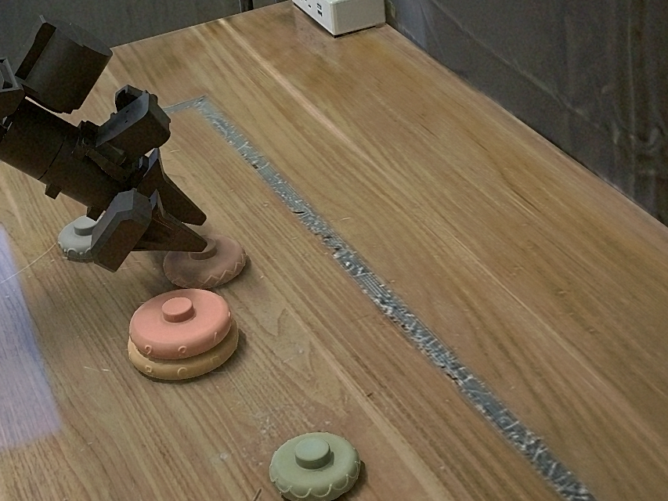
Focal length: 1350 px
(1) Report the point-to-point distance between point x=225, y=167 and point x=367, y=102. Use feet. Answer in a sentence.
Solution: Measured in 3D, the distance from point x=225, y=167 to point x=367, y=102 is 0.6 feet.
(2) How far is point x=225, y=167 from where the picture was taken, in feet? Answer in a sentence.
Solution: The distance from the camera to point x=225, y=167 is 4.6 feet.
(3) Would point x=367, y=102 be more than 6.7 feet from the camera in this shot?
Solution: no
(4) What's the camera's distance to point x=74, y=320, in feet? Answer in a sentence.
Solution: Point x=74, y=320 lies at roughly 3.9 feet from the camera.
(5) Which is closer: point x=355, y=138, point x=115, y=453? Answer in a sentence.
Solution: Of point x=355, y=138 and point x=115, y=453, nearest the camera position is point x=115, y=453.
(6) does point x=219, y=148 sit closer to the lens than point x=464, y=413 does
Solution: no
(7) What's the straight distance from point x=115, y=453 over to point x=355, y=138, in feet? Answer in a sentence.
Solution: The segment joining point x=115, y=453 and point x=355, y=138 has a length of 1.7 feet.
